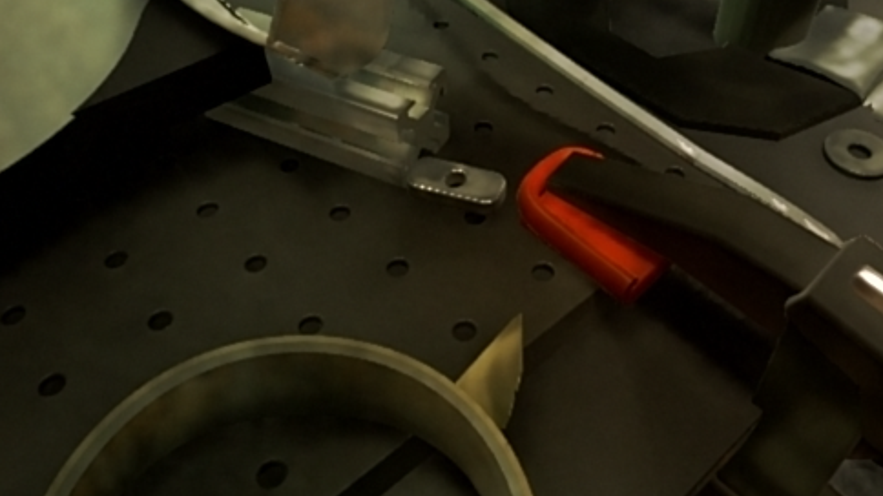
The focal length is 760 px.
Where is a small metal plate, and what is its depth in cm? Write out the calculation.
Position in the image: (433, 181)
Edges: (407, 174), (505, 197)
Apparent span = sqrt((505 - 407)^2 + (197 - 174)^2) = 101 px
Physical span: about 2.7 cm
Distance from the camera = focal length * physical span / apparent span = 760 * 2.7 / 101 = 20.3 cm
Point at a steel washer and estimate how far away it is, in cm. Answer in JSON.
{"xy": [834, 154], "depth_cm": 22.7}
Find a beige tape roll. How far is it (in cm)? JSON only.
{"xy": [393, 389], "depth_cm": 14.3}
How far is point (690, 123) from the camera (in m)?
0.239
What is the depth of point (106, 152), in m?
0.184
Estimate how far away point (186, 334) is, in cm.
17.6
